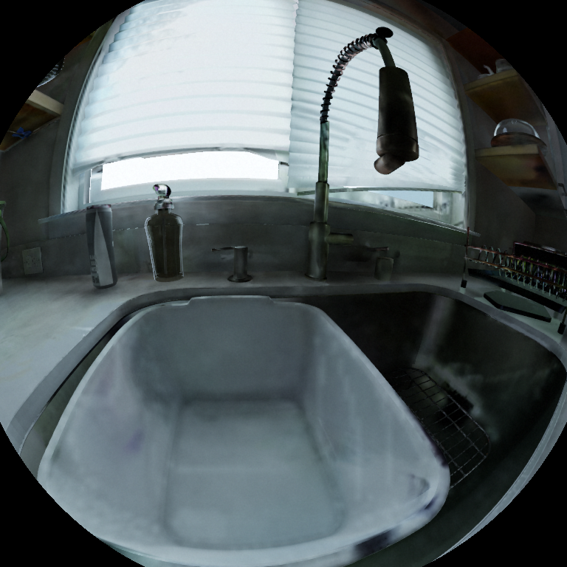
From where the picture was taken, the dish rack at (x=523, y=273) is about 26.4 cm away.
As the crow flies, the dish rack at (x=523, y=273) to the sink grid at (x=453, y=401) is 33.0 cm.
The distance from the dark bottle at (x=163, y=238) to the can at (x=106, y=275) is 13.7 cm.
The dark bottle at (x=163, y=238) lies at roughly 34.6 cm from the camera.
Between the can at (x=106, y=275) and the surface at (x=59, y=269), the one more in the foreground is the can at (x=106, y=275).
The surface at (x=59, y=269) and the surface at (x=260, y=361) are 61.5 cm apart.
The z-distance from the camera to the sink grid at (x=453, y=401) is 34.1 cm.
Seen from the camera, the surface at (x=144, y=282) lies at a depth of 37.2 cm.
